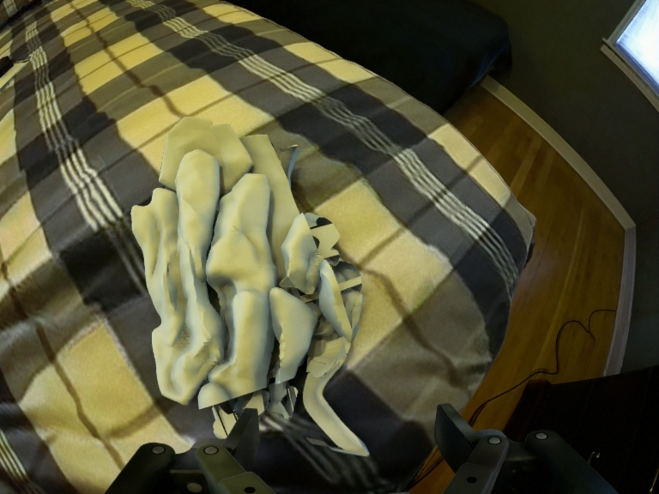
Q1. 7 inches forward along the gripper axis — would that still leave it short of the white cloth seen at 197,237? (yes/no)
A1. no

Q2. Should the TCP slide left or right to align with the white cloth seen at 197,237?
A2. left

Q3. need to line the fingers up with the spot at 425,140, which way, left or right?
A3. right

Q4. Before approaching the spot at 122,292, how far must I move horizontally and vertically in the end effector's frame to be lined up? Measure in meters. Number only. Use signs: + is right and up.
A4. [-0.213, 0.048]

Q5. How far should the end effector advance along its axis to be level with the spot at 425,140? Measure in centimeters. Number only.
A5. 26.4

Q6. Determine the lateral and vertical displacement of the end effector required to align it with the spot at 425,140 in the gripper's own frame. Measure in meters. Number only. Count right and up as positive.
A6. [0.131, 0.257]

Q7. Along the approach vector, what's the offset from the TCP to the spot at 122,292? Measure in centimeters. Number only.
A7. 10.8

